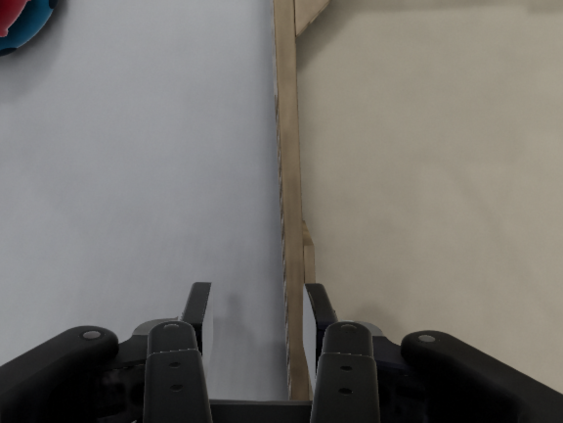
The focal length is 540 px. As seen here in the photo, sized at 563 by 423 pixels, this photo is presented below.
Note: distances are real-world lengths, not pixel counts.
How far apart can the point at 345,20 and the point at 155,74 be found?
0.104 meters

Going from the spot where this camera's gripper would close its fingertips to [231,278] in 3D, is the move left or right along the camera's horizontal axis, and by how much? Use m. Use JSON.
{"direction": "left", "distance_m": 0.022}

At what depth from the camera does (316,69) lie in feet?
0.947

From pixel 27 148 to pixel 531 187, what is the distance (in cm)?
28.0

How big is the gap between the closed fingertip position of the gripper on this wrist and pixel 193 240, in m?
0.131

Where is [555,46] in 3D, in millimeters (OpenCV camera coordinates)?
(144, -87, 292)

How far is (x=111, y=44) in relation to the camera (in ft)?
0.932

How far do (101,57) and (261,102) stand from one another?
0.292 ft

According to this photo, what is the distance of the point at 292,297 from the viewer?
261 millimetres

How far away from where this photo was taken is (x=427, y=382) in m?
0.131

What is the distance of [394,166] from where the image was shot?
0.302 metres

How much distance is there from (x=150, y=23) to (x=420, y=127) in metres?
0.155

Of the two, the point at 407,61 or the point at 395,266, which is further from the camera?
the point at 395,266

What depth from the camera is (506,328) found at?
1.066ft

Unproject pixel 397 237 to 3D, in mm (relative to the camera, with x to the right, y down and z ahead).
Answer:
(65, 15, 310)

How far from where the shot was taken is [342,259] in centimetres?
31.2

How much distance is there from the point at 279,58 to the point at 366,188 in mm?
98

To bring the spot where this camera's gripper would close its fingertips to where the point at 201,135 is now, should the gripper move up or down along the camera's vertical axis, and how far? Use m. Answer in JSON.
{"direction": "up", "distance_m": 0.078}

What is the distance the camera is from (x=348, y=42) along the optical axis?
28.7 cm

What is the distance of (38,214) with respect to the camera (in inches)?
11.88

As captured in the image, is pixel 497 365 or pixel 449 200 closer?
pixel 497 365

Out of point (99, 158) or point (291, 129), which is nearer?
point (291, 129)

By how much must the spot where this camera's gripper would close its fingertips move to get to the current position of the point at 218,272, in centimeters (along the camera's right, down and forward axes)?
(-2.9, -0.1, 12.7)

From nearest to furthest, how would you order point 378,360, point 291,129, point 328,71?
1. point 378,360
2. point 291,129
3. point 328,71

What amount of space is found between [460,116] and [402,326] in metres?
0.124

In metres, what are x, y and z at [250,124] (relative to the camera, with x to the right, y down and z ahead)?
(-0.017, -0.047, 0.296)

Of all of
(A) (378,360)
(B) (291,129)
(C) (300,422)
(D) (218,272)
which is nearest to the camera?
(C) (300,422)
